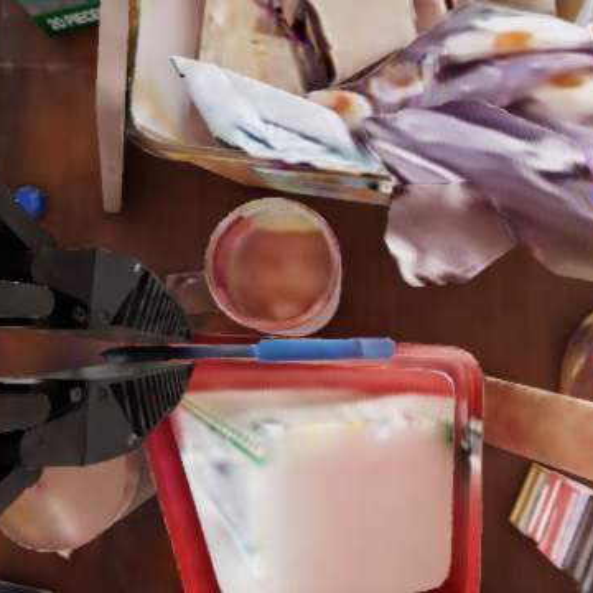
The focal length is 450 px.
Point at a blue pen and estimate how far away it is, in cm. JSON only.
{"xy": [282, 346], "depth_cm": 17.7}
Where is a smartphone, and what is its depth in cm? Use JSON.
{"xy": [114, 121], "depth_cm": 19.8}
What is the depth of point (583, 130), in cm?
22.0
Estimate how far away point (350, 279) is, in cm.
33.5
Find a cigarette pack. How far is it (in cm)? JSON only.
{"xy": [518, 519], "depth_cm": 30.5}
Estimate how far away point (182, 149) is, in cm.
22.7
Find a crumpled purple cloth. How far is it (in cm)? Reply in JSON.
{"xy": [493, 172], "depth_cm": 21.9}
